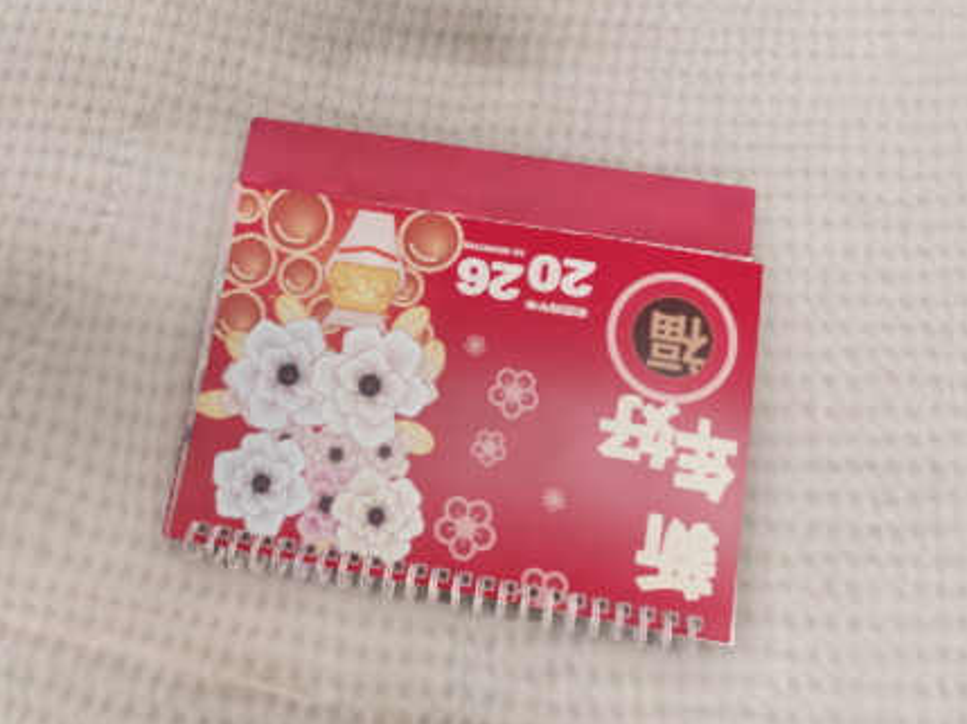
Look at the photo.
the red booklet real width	21 centimetres
